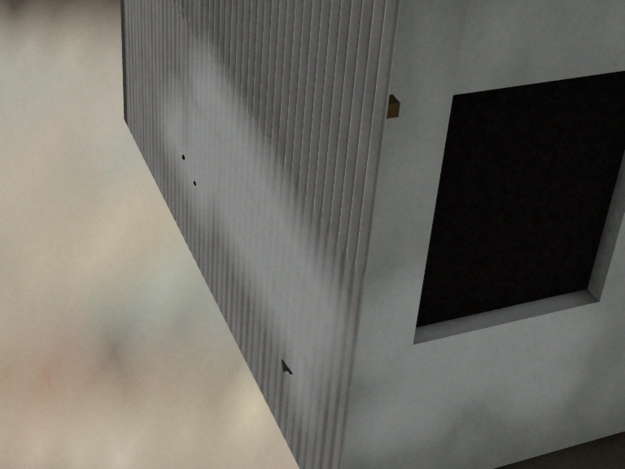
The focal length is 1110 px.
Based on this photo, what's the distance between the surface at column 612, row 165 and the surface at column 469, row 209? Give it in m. 0.60 metres.
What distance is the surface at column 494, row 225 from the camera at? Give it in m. 4.01 metres.
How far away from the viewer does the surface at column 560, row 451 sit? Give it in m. 4.83 metres.
